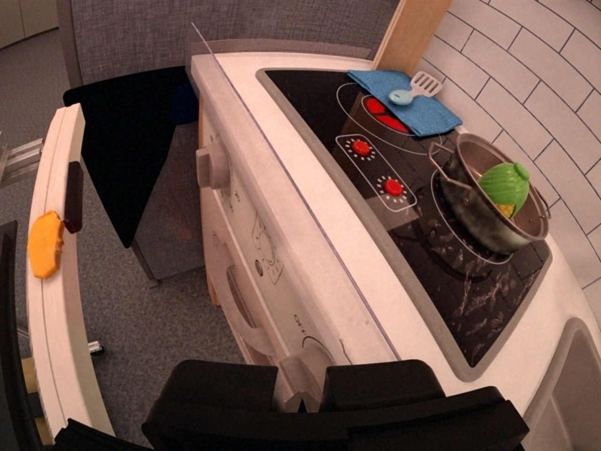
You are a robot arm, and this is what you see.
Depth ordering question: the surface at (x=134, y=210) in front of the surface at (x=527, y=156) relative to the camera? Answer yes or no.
no

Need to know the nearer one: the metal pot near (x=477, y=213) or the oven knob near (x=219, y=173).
the metal pot

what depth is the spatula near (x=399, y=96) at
about 22.4 centimetres

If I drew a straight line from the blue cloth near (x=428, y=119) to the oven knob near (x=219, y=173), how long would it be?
about 20.3 centimetres

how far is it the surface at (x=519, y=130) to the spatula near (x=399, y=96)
about 14.7 centimetres

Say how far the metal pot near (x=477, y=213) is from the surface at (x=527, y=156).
about 16.8 centimetres

